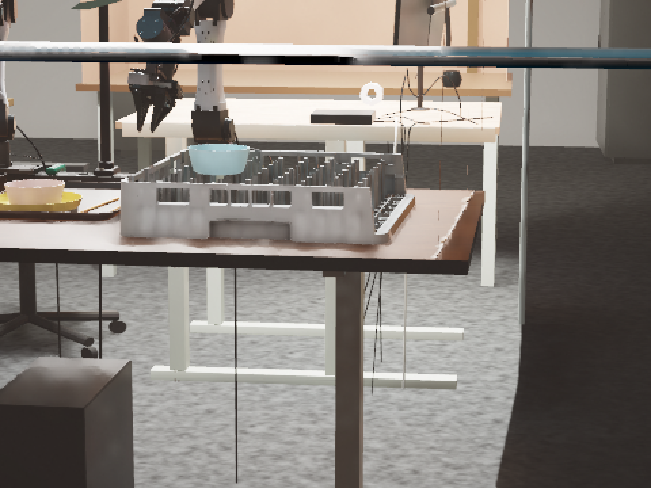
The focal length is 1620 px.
### Estimate the distance from the camera to pixel (412, 61). Give it in metres. Leave out the unit.
2.58

### Depth to pixel (79, 54), please. Give it in metres. Leave out the unit.
2.71

### Give me the range from the camera to pixel (174, 58). Give it in metres. Leave out the unit.
2.62

### How far is pixel (72, 46) located from pixel (79, 54)? Give it in metres. Leave out the unit.
0.05

### In this picture, how far from the camera is pixel (171, 45)? Give it in metres. Leave out the unit.
2.70

### What distance is there between pixel (174, 58) and pixel (412, 61)? Give it in metres. Leave out the unit.
0.39

